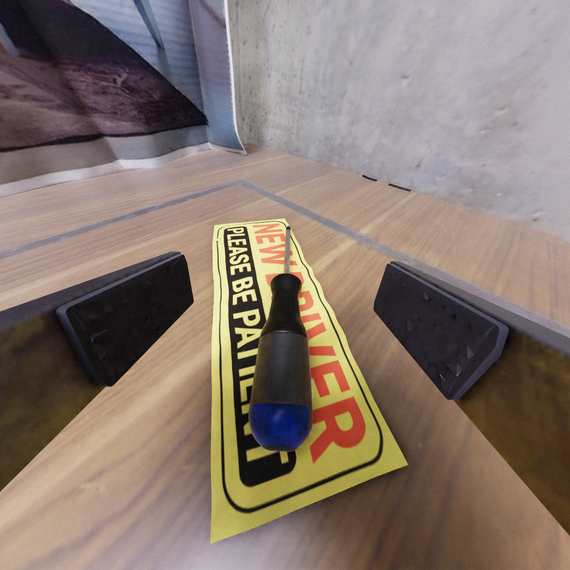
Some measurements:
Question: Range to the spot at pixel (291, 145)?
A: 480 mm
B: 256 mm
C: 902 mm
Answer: A

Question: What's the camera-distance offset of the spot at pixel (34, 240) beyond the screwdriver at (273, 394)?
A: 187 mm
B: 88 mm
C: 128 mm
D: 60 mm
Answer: C

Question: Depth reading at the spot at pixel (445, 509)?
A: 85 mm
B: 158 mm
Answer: A

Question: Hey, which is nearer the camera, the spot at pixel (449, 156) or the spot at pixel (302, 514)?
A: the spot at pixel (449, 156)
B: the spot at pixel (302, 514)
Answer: B

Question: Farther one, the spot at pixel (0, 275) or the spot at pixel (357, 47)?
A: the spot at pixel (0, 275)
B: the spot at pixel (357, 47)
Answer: B

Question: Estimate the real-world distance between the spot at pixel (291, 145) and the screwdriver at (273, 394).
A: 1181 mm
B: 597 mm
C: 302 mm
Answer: B

